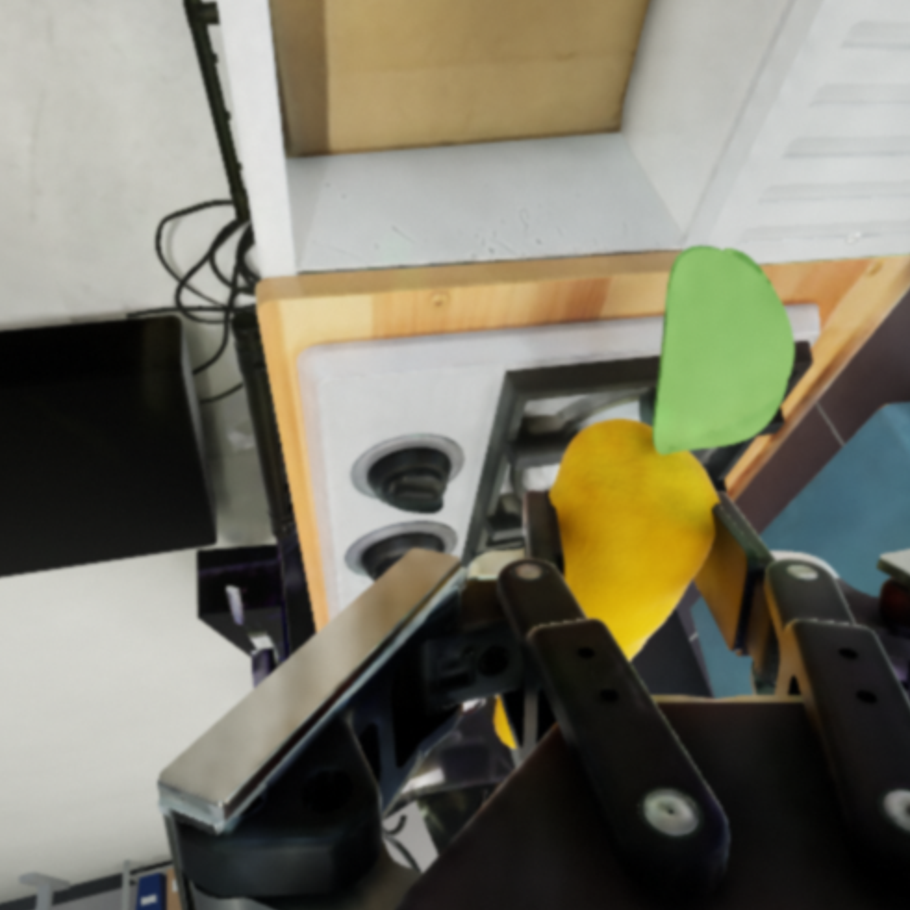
the stove knob @ x=416, y=479 grasp width:
3.5 cm
the toy carrot @ x=727, y=377 / the stove knob @ x=416, y=479 distance:
16.9 cm
distance from camera to the stove knob @ x=416, y=479:
28.9 cm
